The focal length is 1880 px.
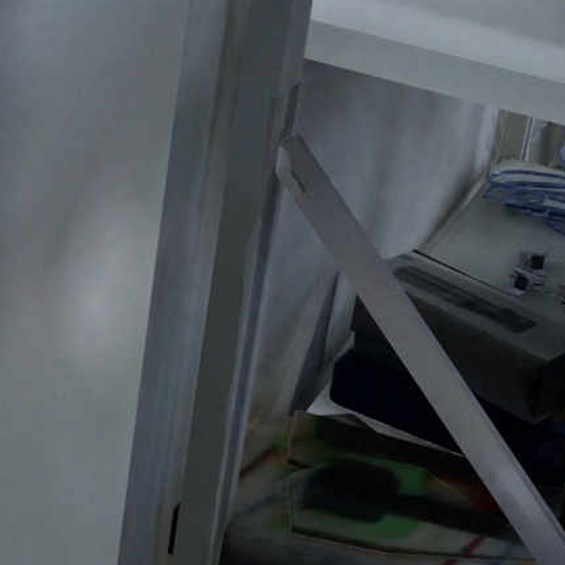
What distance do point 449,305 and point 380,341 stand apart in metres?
0.088

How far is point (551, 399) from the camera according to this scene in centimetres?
172.0

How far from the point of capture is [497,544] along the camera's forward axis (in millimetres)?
1543

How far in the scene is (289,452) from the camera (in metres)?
1.631

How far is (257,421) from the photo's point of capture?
1687 millimetres

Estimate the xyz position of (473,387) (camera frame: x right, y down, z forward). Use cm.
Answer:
(17.7, 9.7, 174.7)

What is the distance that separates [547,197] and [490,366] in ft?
2.107

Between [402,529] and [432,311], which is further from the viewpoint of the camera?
[432,311]

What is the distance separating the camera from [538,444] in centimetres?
173.5

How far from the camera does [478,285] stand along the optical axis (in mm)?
1806

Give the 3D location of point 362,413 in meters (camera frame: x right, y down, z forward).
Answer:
(0.077, 0.126, 1.817)

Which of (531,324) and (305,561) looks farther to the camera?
(531,324)

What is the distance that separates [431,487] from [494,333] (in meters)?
0.180

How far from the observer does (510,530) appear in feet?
5.137

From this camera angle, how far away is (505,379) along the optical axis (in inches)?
67.69

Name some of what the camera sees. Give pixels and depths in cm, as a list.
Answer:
- package (415, 520): 156.0 cm
- light grey clip assembly (531, 264): 217.6 cm

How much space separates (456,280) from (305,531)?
37.8 centimetres
